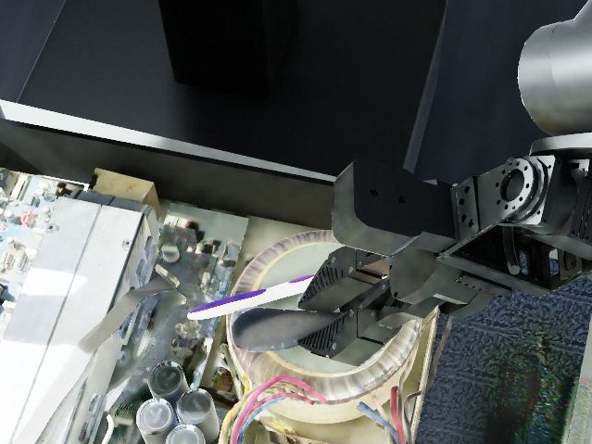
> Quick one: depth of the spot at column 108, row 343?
The photo places the spot at column 108, row 343 at a depth of 37 inches.
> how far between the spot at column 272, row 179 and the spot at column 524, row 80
The segment joining the spot at column 272, row 179 and the spot at column 524, row 80 has a length of 13 inches.
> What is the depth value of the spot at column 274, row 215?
From the viewpoint of this photo, the spot at column 274, row 215 is 41 inches away.
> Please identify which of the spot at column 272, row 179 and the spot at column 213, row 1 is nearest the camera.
In this photo, of the spot at column 272, row 179 and the spot at column 213, row 1, the one closer to the camera is the spot at column 272, row 179.
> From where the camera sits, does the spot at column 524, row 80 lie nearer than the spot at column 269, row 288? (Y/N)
Y
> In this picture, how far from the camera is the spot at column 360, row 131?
The spot at column 360, row 131 is at a depth of 65 inches.
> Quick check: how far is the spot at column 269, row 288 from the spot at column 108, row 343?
Taking depth into account, the spot at column 269, row 288 and the spot at column 108, row 343 are 6 inches apart.
